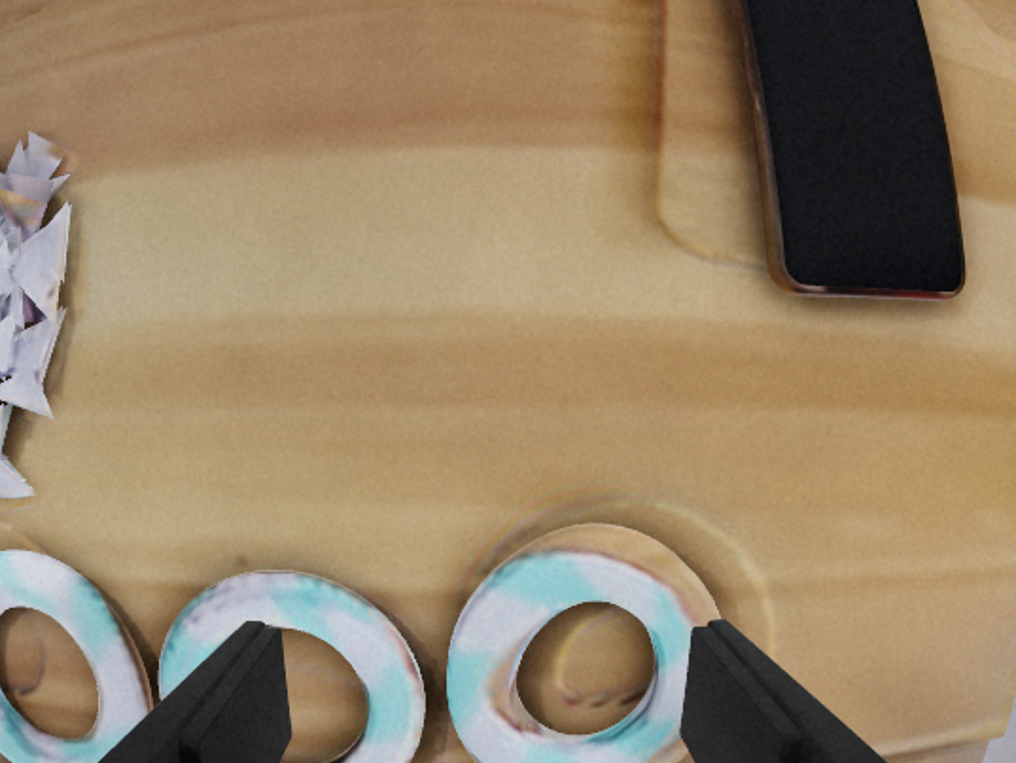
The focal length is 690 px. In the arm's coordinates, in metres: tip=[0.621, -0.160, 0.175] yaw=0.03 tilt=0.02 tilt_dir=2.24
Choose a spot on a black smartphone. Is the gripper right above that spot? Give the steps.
Black smartphone: pixel (871, 82)
Where the gripper would land: (485, 549)
Offset right in the image ~ 0.132 m
Offset up in the image ~ 0.162 m
Image right, in the arm's axes = (cos(yaw), sin(yaw)) = (cos(0.03), sin(0.03)) = (1.000, 0.030)
Image up, in the arm's axes = (-sin(yaw), cos(yaw)) = (-0.030, 1.000)
Move = offset right * image right + offset up * image up = 0.132 * (1.000, 0.030) + 0.162 * (-0.030, 1.000) = (0.127, 0.166) m
Target = tip + move = (0.621, -0.160) + (0.127, 0.166) = (0.748, 0.006) m
Distance to move = sqrt(0.127**2 + 0.166**2) = 0.209 m
Lined up (within 0.02 m)? 0.209 >= 0.02, so no
